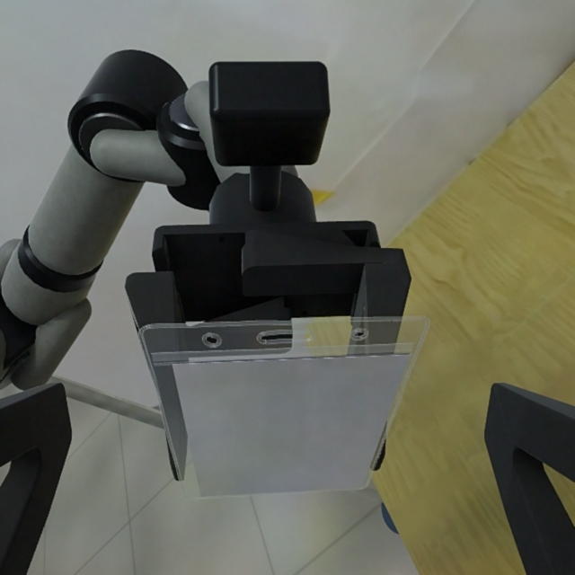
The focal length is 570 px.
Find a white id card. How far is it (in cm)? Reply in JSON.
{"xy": [241, 438], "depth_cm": 19.3}
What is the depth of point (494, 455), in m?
0.12
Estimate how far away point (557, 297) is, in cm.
58.9
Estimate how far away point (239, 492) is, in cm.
23.1
